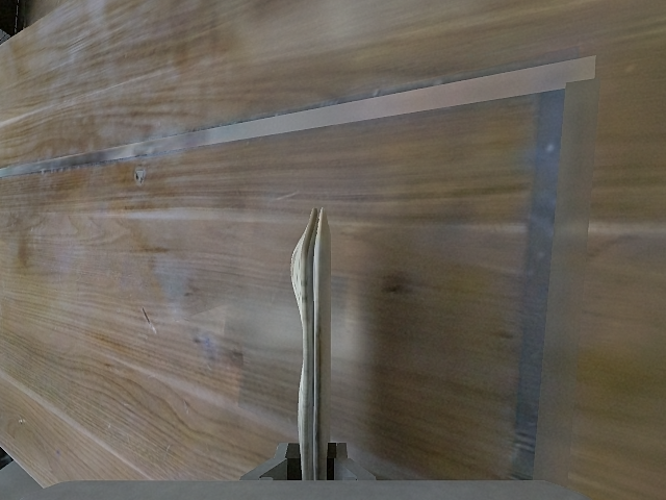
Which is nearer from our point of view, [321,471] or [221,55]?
[321,471]

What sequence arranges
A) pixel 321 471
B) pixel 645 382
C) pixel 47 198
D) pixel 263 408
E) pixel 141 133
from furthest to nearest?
pixel 47 198 → pixel 141 133 → pixel 263 408 → pixel 645 382 → pixel 321 471

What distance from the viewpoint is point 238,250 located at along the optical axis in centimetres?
32.6

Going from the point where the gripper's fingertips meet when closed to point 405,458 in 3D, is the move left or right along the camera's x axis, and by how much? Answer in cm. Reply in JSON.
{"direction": "right", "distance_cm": 6.0}

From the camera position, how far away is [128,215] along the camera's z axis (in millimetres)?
425

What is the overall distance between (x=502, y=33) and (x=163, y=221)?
14.11 inches

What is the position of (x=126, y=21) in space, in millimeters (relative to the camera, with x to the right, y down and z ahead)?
(-275, -304, 458)

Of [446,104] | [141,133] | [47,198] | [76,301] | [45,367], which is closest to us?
[446,104]

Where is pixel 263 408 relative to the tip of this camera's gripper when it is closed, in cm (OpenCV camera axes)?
(-5.0, 3.1, 12.0)

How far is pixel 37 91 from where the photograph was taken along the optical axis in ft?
1.934

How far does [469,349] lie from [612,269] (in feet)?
0.293

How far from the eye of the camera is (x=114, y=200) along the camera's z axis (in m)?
0.442

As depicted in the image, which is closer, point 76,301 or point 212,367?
point 212,367

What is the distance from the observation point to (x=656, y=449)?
173mm

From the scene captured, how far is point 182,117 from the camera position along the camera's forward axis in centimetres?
38.3

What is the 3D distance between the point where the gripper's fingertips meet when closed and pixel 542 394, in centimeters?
13.4

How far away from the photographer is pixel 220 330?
0.332m

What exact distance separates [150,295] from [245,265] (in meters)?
0.149

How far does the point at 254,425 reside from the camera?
0.994 ft

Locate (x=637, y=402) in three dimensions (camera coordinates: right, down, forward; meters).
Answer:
(0.157, 0.078, 0.177)

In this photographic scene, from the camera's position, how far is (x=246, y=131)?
332mm

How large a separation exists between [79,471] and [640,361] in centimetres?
59.5

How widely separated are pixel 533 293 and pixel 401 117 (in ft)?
0.489

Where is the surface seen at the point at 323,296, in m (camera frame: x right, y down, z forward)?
(-0.005, 0.022, 0.161)

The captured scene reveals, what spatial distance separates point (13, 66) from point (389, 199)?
2.717ft

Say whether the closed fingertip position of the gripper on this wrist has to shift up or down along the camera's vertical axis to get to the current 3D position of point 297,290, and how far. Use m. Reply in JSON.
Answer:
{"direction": "up", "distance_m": 0.086}

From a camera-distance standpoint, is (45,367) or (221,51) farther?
(45,367)
